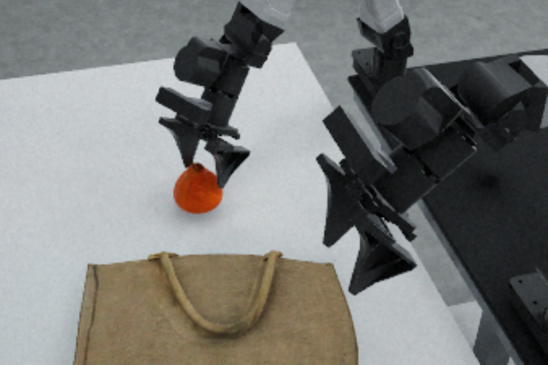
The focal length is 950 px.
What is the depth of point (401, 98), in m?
0.941
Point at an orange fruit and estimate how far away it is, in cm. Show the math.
Position in the image: (196, 195)
Endpoints: (178, 177), (218, 205)
Size in pixels = √((218 - 178)² + (205 - 177)²) = 49 px
Actual size ≈ 8.2 cm
Distance from the camera = focal length · actual size / size in pixels = 950 · 8.2 / 49 = 159.0 cm
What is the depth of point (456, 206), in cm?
150.4
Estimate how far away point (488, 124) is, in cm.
95.1
